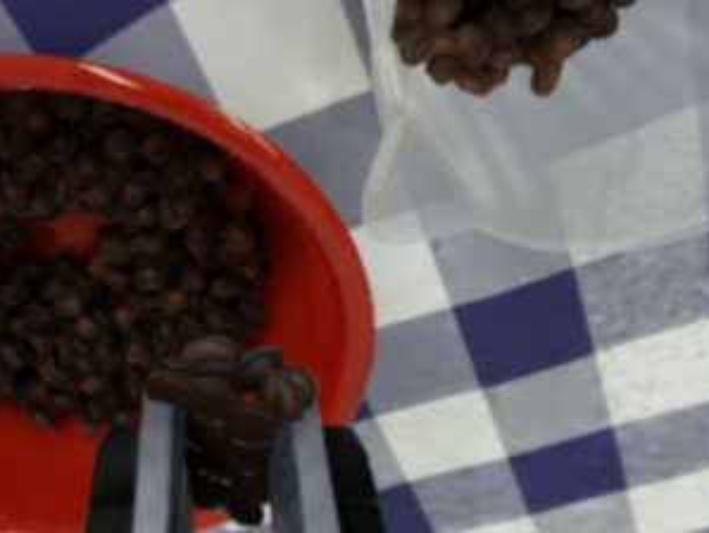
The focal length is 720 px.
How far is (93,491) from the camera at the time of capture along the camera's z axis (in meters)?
0.10

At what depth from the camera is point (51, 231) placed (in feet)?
0.67

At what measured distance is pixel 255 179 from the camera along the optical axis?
0.636 ft

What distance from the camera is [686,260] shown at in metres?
0.26

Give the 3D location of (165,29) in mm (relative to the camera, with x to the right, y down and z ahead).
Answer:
(-50, -63, 181)

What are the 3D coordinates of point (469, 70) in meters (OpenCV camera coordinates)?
(0.024, -0.044, 0.168)

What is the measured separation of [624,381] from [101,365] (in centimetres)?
19.2

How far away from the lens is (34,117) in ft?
0.55

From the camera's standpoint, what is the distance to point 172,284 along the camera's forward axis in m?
0.22

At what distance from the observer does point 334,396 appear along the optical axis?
0.20m

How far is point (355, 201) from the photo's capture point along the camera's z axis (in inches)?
8.85

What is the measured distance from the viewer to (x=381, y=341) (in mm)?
263

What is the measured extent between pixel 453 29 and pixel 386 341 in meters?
0.13

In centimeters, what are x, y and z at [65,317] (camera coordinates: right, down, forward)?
(-9.0, 1.6, 21.2)
